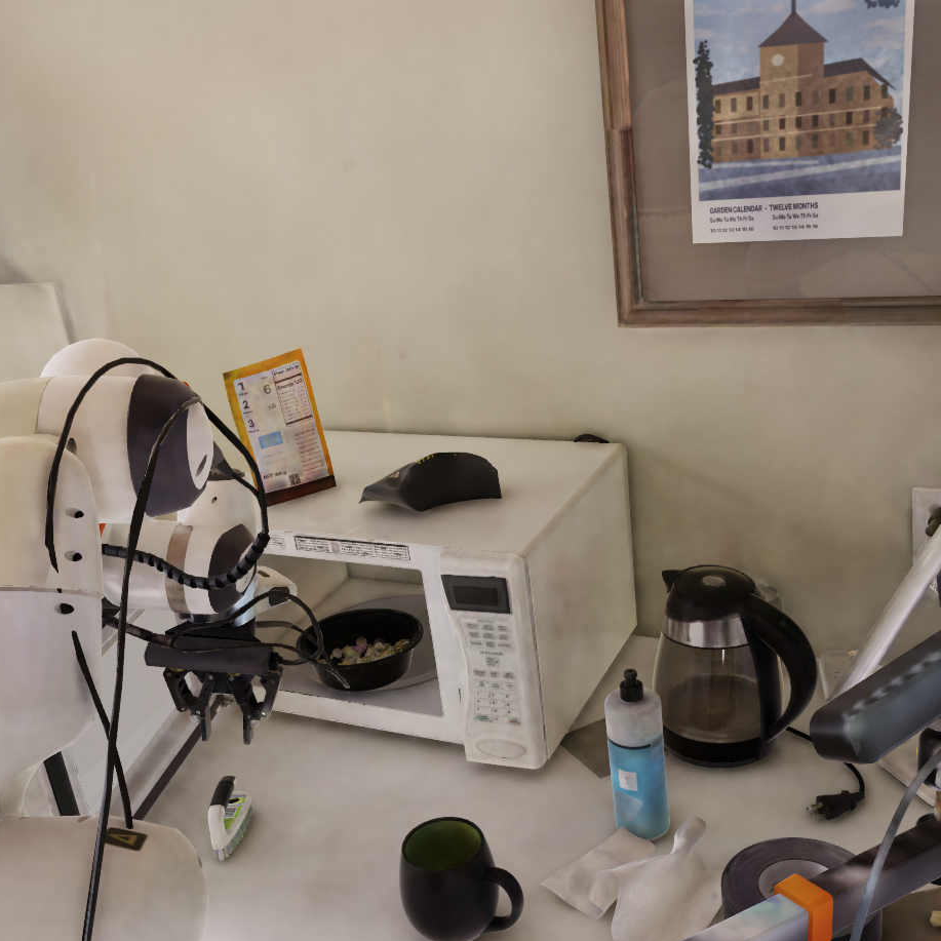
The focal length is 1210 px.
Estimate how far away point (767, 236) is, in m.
1.513
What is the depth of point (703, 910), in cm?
127.7
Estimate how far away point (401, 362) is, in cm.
183.6
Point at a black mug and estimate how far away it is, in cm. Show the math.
Position in the image: (445, 898)
Opposite edges: (435, 818), (476, 938)
Size in pixels = √((476 − 435)² + (938 − 818)²) = 127 px
Actual size ≈ 13.0 cm
Depth = focal length × actual size / size in pixels = 1210 × 13.0 / 127 = 123.9 cm
